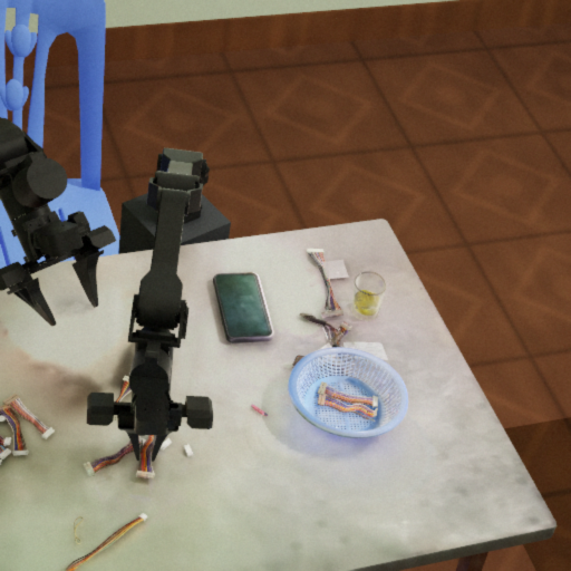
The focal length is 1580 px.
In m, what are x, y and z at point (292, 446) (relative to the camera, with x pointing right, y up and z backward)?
(0.011, -0.252, -2.464)

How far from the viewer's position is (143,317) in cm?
226.8

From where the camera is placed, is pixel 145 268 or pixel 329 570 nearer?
pixel 329 570

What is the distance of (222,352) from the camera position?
2.589 m

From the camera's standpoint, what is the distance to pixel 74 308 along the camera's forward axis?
261.9cm

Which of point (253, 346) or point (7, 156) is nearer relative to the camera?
point (7, 156)

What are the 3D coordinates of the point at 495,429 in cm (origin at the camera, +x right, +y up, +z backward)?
(33.9, -23.3, -254.3)

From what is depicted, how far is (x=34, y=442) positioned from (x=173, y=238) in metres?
0.384

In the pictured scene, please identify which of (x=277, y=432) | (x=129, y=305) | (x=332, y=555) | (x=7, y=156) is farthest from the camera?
(x=129, y=305)

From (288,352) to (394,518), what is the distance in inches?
14.30

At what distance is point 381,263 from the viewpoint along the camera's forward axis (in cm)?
279.4

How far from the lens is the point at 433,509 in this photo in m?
2.410

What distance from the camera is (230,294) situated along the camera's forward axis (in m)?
2.671

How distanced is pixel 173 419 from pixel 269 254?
569 millimetres

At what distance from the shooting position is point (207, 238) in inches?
110.67

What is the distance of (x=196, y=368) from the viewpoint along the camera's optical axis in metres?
2.557

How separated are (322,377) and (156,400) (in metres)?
0.372
